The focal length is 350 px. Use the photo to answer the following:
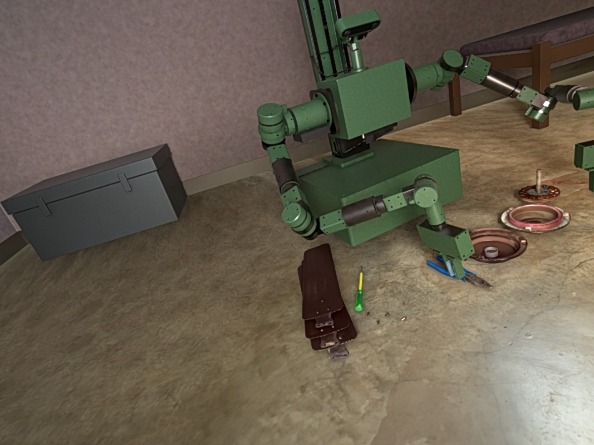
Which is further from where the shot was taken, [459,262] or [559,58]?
[559,58]

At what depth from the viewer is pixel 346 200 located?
117.8 centimetres

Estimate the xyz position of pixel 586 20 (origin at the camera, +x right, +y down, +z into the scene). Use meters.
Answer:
(1.559, -1.089, 1.890)

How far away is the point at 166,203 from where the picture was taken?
222.0 centimetres

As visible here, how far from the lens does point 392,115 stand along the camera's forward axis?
4.132ft

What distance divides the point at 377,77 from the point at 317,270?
701mm

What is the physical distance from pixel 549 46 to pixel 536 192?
3.494 feet

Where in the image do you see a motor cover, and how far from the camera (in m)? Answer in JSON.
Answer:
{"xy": [539, 216], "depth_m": 1.219}

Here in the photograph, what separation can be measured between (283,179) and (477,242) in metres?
0.684

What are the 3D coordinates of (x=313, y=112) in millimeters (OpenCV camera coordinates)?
(56, -372, 1180)

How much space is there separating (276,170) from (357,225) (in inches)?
13.69

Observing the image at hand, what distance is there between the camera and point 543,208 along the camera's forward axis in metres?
1.206

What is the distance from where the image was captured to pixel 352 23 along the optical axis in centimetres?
111.7

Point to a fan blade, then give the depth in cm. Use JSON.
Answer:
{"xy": [324, 300], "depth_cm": 108.2}

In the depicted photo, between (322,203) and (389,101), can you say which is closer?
(389,101)

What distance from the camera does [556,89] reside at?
1.242 meters

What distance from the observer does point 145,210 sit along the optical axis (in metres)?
2.215

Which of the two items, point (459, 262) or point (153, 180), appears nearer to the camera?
point (459, 262)

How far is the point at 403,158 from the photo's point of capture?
1.372m

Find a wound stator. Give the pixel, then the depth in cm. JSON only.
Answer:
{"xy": [541, 193], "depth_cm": 129.9}
